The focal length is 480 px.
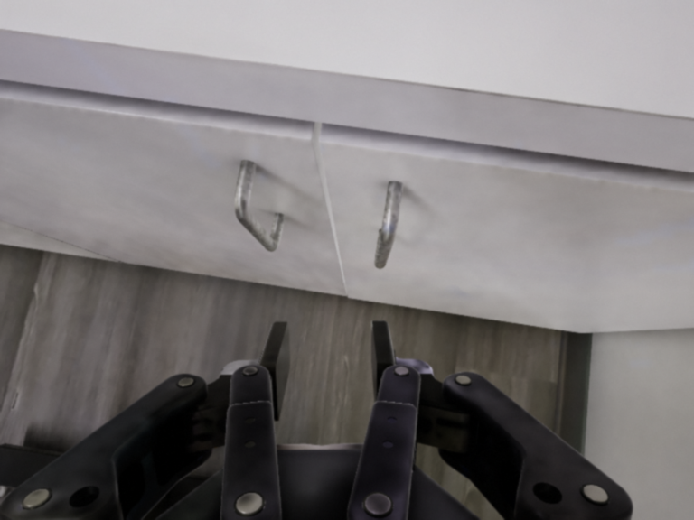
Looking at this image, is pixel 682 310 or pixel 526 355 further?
pixel 526 355

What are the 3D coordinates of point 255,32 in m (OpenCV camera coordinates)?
(-0.030, -0.076, 0.158)

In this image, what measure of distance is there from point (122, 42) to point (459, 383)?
0.508 ft

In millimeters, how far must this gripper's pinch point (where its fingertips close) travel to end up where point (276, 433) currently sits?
846

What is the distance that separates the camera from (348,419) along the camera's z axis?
97.0 centimetres

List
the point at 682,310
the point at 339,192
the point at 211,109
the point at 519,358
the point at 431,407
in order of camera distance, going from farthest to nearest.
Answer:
the point at 519,358 > the point at 682,310 > the point at 339,192 > the point at 211,109 > the point at 431,407

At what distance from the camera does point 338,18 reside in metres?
0.158

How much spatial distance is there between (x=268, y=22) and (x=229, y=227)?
0.281 metres

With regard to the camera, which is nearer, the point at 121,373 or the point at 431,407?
the point at 431,407

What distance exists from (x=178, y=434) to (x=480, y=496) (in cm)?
95.2

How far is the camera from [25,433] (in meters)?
0.979

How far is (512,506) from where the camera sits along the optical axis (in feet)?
0.408

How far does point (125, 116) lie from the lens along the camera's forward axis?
21.3 cm

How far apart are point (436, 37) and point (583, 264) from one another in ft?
0.849

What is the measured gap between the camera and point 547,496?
106 mm

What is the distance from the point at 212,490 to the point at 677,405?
0.716 metres

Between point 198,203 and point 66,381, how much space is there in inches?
33.57

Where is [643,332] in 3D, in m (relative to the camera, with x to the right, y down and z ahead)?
(0.455, 0.111, 0.728)

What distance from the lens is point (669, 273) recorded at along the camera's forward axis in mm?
342

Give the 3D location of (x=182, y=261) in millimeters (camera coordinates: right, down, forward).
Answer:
(-259, 2, 751)

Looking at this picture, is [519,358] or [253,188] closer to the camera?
[253,188]

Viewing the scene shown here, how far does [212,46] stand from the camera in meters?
0.157

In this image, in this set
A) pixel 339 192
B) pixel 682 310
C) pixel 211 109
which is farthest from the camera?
pixel 682 310

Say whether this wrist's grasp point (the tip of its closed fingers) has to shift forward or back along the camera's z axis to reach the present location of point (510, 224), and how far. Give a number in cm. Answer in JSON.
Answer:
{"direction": "forward", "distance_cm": 8.6}

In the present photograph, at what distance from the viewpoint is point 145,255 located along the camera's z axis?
756 mm

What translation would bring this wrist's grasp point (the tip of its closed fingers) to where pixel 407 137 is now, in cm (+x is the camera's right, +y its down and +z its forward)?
(3.3, -8.7, 0.9)

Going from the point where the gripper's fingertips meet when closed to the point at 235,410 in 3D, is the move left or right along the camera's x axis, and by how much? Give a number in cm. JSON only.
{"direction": "left", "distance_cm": 2.3}
